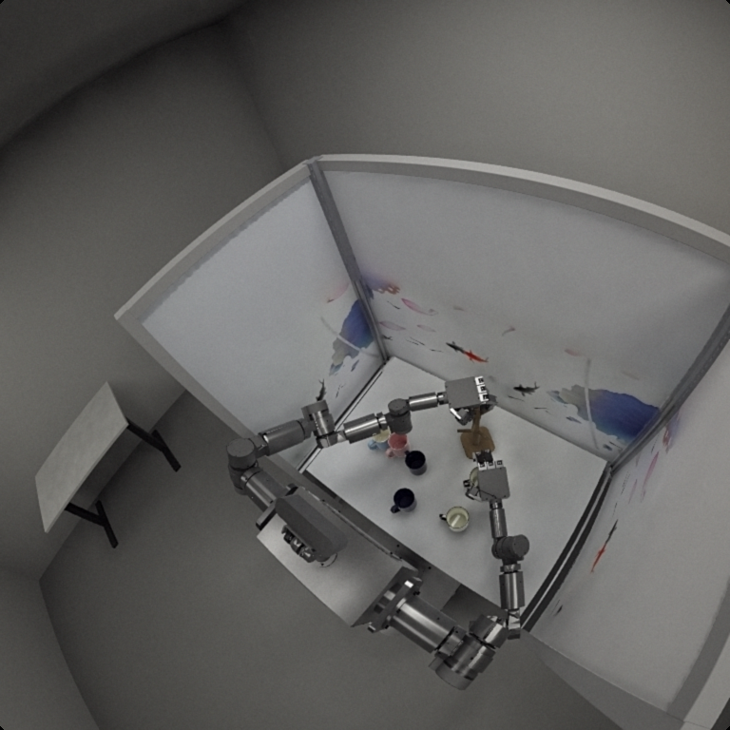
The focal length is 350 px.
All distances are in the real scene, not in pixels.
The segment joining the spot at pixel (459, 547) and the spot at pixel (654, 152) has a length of 1.94 metres.
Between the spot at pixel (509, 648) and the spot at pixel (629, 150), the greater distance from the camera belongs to the spot at pixel (509, 648).
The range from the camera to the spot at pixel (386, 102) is 1.80 metres.
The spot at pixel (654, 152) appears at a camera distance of 1.03 metres.
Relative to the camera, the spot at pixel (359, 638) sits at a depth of 1.59 metres.
